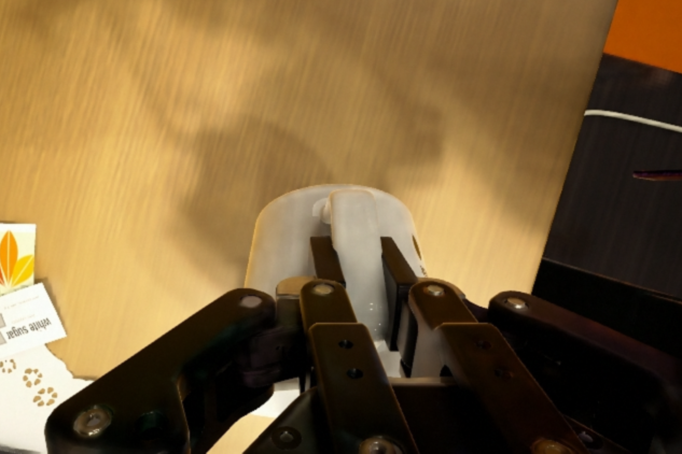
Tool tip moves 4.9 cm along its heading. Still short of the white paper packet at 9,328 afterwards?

Yes.

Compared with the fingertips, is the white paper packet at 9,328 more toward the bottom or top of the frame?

Bottom.

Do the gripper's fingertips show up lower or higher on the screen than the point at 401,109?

Lower.

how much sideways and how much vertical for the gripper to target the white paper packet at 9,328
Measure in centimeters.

left 18.4, down 9.2

